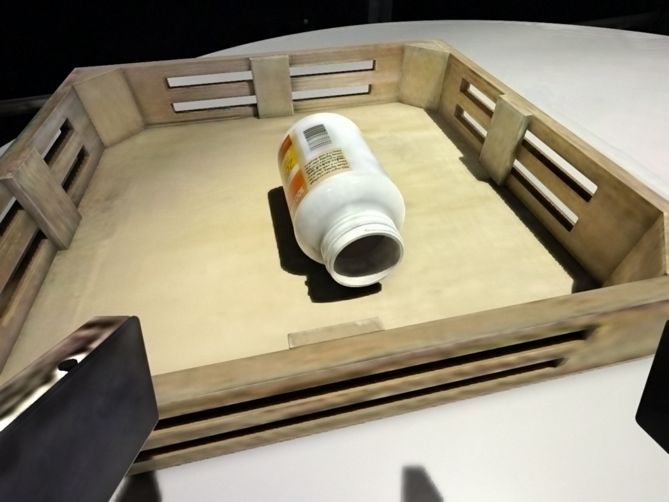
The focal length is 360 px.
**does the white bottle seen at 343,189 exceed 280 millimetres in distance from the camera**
Nope

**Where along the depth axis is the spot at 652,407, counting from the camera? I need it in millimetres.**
60 millimetres

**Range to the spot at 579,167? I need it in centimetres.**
18.3 centimetres

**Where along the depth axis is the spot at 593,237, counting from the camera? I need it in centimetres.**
18.1 centimetres

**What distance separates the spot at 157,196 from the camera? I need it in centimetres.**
24.0 centimetres

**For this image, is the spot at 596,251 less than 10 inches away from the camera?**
Yep

